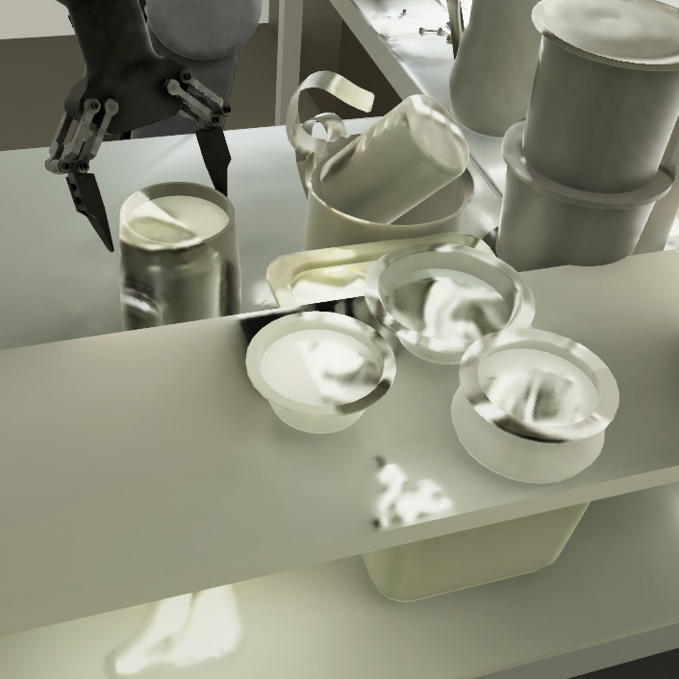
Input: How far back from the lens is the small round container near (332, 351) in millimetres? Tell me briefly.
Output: 561 millimetres.
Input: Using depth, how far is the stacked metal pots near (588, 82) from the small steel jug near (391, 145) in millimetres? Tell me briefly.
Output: Best guess: 170 millimetres.
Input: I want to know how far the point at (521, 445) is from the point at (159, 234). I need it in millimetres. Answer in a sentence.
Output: It's about 331 millimetres.
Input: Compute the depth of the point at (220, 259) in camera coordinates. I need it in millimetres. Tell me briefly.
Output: 705 millimetres, roughly.
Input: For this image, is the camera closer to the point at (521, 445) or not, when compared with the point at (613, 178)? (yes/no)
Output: Yes.
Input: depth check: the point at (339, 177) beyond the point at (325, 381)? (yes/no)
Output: Yes.
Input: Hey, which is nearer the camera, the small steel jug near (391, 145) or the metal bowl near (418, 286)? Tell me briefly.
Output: Should be the metal bowl.
